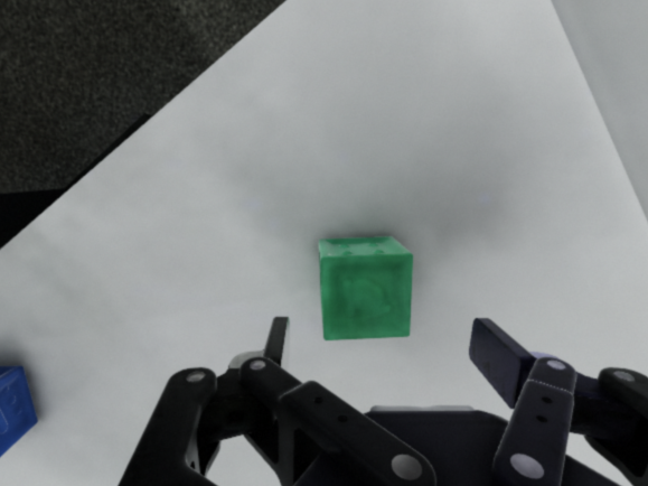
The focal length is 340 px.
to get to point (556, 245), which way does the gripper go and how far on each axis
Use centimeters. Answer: right by 15.3; up by 1.8; forward by 8.9
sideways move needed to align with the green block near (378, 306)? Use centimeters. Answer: right by 0.8
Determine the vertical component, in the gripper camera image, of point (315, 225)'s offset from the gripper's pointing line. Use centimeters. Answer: up by 3.5
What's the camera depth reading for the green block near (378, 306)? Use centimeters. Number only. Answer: 20.4
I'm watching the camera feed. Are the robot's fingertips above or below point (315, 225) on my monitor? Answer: Below
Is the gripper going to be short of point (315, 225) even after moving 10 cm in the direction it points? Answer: No
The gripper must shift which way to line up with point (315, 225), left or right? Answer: left
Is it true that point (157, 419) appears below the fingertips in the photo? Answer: Yes
